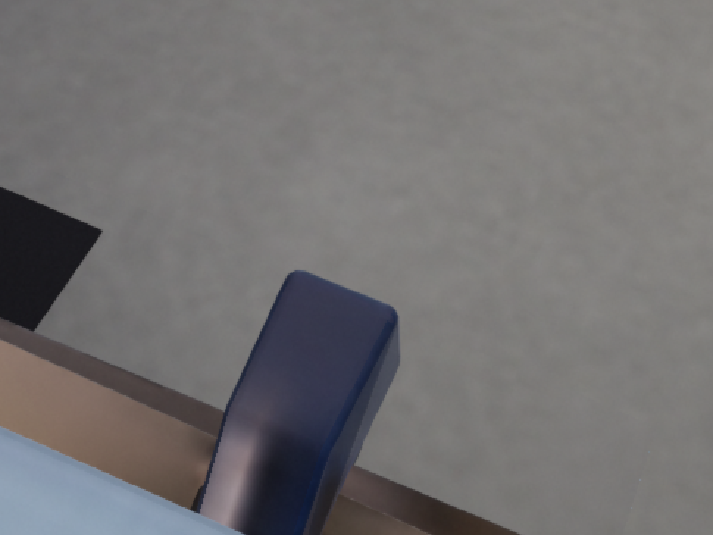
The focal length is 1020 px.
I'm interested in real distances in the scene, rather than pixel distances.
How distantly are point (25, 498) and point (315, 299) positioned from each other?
0.06 m

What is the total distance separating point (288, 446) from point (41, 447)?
4.4 cm

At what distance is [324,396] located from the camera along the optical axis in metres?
0.14

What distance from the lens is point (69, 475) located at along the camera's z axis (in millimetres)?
93

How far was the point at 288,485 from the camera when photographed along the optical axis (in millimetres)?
135

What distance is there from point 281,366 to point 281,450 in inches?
0.44

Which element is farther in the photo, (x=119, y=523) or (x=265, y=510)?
(x=265, y=510)

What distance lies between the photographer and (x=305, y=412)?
136mm

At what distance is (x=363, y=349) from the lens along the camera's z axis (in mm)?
139

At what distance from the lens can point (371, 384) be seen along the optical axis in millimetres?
143

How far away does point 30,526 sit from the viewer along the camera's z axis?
90mm

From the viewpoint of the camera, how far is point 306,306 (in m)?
0.14

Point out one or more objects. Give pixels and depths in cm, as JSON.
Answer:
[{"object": "blue clamp", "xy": [278, 456], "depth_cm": 13.5}]

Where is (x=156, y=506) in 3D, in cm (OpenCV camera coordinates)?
(-1.8, 2.2, 9.3)

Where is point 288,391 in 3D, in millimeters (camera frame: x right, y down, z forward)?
(-9, 17, 137)

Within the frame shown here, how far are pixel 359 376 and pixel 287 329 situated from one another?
0.01m

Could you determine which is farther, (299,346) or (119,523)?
(299,346)

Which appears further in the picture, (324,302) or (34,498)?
(324,302)
